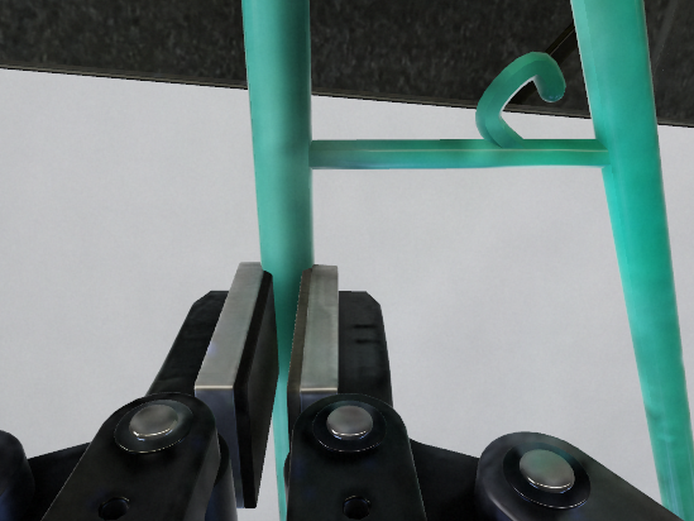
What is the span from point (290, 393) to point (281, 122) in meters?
0.039

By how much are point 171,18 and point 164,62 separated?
0.224 ft

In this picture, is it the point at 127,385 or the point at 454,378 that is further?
the point at 454,378

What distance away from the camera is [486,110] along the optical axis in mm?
81

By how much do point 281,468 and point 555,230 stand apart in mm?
182

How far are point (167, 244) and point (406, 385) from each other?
13.3 cm

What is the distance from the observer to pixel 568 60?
0.964 meters

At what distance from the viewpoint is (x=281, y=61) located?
2.89 inches

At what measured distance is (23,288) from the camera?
0.212 metres

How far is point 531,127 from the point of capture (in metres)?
0.223

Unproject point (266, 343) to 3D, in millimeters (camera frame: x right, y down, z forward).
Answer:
(-12, 13, 80)

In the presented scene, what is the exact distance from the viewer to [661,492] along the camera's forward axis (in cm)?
12.4

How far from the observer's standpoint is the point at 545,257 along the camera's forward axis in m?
0.248

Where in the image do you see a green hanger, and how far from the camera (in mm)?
(291, 148), 79 mm

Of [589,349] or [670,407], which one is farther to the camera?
[589,349]

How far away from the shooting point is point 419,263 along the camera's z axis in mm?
238

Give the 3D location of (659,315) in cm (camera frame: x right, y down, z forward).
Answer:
(5.7, 1.0, 9.7)

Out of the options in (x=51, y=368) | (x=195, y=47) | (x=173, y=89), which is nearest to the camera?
(x=173, y=89)
